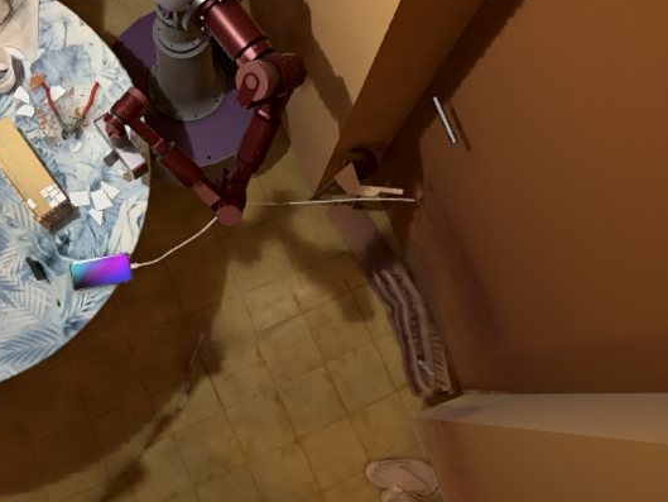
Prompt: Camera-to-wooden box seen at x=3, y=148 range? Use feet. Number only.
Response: 6.9

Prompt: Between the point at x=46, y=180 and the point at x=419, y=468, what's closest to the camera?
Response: point at x=46, y=180

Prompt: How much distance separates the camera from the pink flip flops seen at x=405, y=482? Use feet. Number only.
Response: 9.6

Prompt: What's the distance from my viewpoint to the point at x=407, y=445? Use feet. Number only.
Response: 9.7

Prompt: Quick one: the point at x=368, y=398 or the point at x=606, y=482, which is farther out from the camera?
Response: point at x=368, y=398

